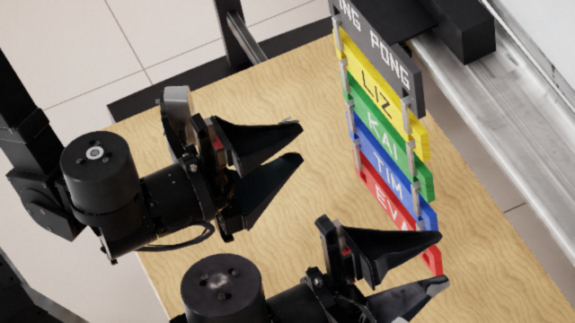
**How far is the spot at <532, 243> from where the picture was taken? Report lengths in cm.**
242 cm.

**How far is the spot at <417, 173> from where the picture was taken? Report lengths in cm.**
142 cm.

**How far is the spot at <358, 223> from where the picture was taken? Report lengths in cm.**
168 cm.

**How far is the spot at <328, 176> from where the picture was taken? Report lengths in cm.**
173 cm.

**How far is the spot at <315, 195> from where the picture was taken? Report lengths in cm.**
172 cm.

